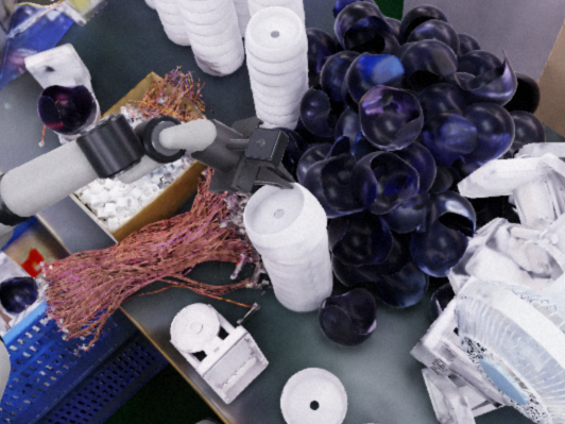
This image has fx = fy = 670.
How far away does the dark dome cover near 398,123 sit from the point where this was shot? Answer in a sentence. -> Relative to the camera, the dark dome cover near 398,123 sits at a depth of 113.1 cm.
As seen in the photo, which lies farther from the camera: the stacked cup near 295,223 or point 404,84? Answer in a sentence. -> Between the stacked cup near 295,223 and point 404,84, the more distant from the lens is point 404,84.
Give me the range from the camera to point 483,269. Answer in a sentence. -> The distance between the camera and point 483,269 comes out to 110.1 cm.
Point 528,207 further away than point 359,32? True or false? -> False.
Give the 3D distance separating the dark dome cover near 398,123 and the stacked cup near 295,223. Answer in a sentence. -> Measured point to point, the dark dome cover near 398,123 and the stacked cup near 295,223 are 35.0 cm apart.
